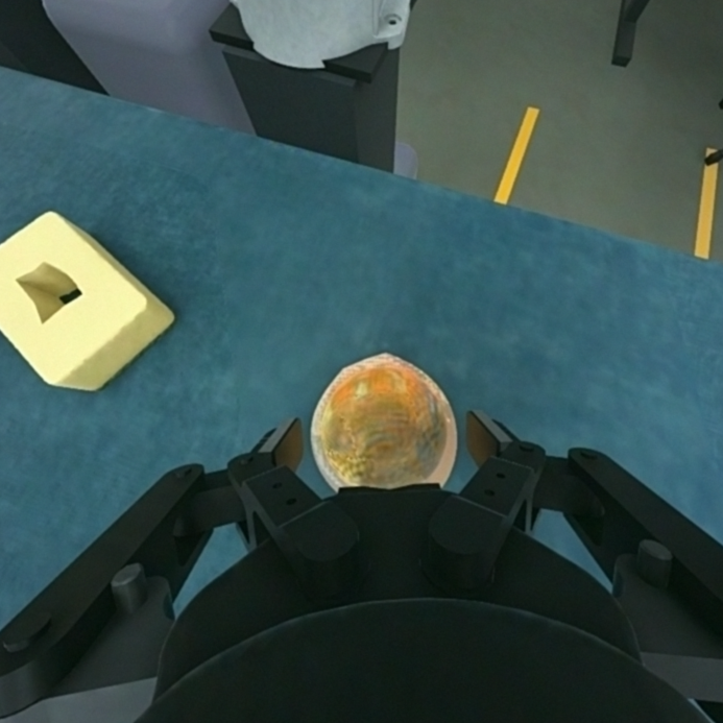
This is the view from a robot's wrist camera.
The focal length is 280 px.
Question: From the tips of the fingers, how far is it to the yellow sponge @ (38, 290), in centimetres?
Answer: ~24.7cm

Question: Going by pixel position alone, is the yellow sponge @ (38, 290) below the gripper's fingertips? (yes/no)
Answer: No

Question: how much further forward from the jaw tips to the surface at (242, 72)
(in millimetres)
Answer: ~198mm

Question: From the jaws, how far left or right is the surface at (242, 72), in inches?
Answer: 5.6in left

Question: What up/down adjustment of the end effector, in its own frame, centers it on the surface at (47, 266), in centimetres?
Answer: 9.0cm up

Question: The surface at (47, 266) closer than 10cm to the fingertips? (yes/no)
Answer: No

